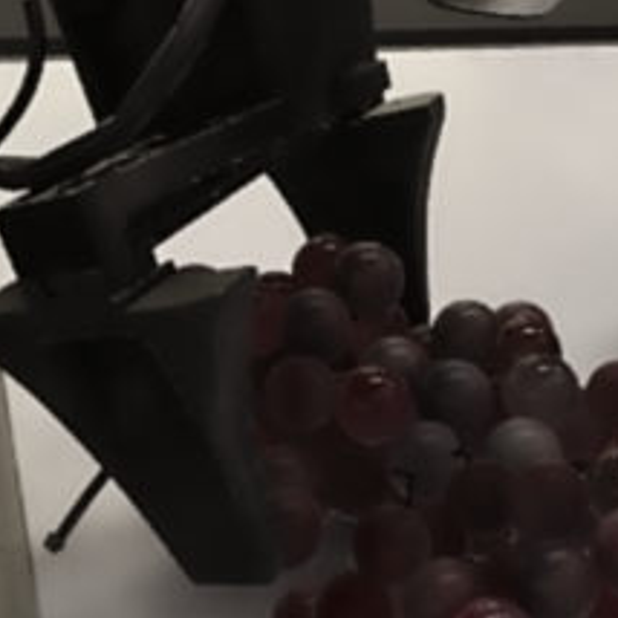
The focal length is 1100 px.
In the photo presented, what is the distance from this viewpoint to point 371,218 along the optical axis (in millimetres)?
311

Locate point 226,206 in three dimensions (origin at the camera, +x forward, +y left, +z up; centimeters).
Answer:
(54.5, 4.0, 5.0)

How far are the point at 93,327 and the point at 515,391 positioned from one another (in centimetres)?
11.0

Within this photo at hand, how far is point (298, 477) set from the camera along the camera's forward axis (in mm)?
261

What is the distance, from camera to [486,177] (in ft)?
1.966

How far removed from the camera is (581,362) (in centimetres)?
39.8

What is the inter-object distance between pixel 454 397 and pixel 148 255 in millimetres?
89

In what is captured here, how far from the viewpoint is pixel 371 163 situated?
305 mm

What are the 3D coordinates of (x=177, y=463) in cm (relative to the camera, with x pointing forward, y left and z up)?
(22.6, 2.7, -3.1)

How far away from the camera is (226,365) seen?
0.204 meters

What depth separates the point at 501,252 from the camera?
19.57 inches

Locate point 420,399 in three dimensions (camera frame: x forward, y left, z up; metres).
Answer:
(0.267, -0.027, -0.022)

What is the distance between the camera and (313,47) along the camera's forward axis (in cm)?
22.5

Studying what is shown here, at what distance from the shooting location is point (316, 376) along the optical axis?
0.864 feet
